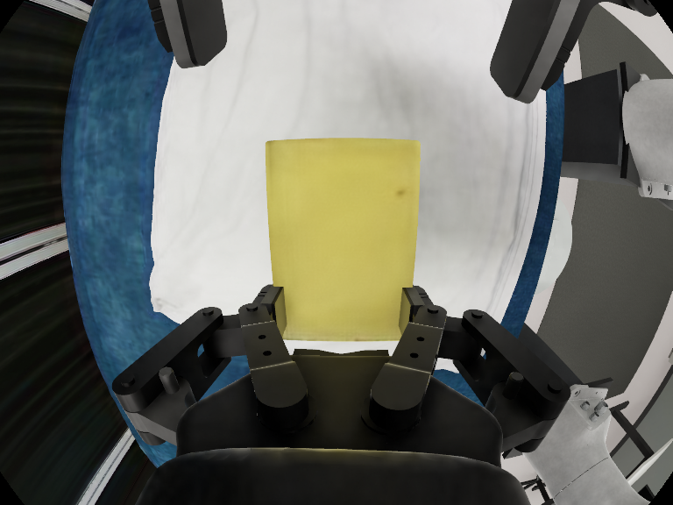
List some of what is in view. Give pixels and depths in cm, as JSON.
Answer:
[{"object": "yellow sponge", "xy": [369, 259], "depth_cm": 13.0}]

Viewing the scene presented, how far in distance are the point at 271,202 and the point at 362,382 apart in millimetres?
87

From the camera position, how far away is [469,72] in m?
0.20

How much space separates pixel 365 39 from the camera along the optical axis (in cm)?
19.3

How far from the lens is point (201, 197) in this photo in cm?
23.9

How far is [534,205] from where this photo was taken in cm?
22.9

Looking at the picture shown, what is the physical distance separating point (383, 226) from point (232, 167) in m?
0.17

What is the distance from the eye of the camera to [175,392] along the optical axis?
0.07m

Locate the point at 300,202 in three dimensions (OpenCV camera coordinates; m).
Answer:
(-0.016, -0.023, 0.123)

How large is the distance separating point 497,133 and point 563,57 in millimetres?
199

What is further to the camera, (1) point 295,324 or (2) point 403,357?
(1) point 295,324

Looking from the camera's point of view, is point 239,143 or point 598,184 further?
point 598,184

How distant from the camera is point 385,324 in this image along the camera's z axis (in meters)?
0.14

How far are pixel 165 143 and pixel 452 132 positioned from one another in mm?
273

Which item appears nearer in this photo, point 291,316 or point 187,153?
point 291,316

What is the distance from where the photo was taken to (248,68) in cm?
20.4

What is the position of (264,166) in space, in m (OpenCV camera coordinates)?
(-0.063, -0.075, 0.228)

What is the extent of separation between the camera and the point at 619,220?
0.89 meters
